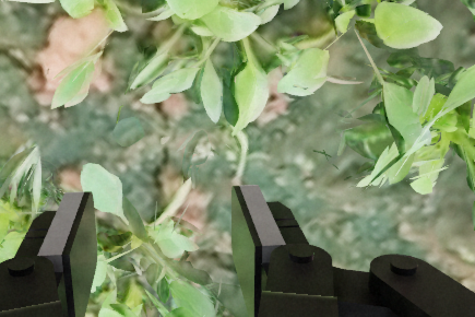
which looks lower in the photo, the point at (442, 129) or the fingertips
the fingertips
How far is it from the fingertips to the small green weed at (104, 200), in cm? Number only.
10.7
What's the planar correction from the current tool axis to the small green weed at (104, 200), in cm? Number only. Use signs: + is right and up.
[-2.6, -3.4]
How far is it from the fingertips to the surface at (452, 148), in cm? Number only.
17.8
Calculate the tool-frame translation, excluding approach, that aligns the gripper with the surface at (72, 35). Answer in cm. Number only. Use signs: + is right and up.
[-3.9, 3.5]
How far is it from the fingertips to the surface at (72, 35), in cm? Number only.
13.5
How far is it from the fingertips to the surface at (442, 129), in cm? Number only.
16.3
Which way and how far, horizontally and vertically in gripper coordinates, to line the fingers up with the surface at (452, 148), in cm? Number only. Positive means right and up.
[13.6, -1.8]
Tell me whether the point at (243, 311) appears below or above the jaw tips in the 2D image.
below
